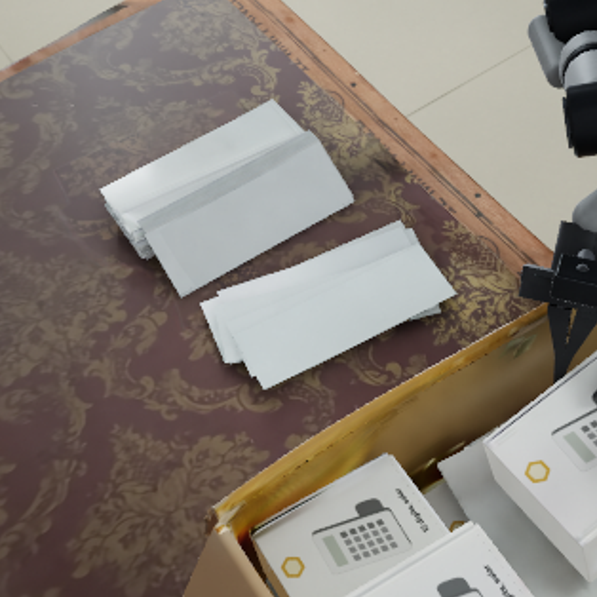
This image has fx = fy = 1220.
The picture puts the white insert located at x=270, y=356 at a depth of 141 centimeters.
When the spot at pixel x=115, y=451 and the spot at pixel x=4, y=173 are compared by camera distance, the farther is the spot at pixel x=4, y=173.
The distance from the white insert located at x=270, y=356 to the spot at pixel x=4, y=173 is 50 centimeters.
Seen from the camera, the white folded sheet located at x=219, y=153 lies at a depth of 159 centimeters.
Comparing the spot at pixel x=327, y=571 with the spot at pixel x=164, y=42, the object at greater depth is the spot at pixel x=164, y=42.
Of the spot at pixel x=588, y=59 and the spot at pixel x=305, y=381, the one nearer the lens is the spot at pixel x=588, y=59.
